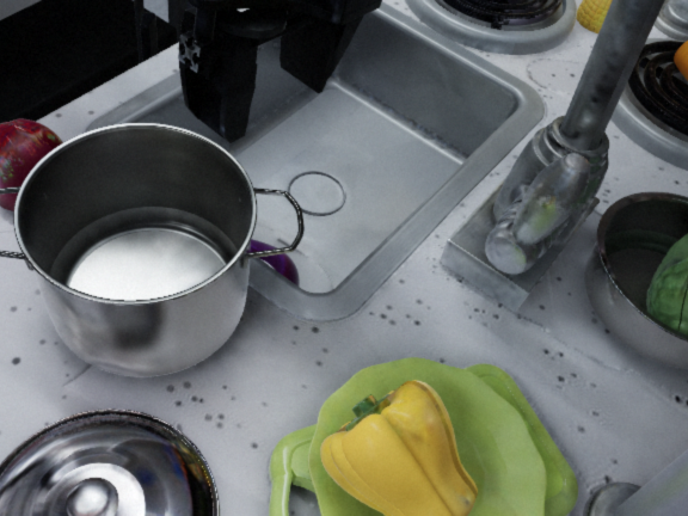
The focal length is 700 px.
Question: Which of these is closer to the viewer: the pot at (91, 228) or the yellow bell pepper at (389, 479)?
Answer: the yellow bell pepper

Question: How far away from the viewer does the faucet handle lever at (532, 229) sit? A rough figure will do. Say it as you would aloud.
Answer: thirty-one centimetres

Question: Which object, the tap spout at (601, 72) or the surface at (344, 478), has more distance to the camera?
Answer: the tap spout at (601, 72)

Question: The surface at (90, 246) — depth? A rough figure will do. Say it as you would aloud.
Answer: thirty-four centimetres

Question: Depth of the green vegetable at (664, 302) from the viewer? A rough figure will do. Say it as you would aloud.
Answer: thirty-three centimetres

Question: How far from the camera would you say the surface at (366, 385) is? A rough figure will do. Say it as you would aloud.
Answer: thirty centimetres

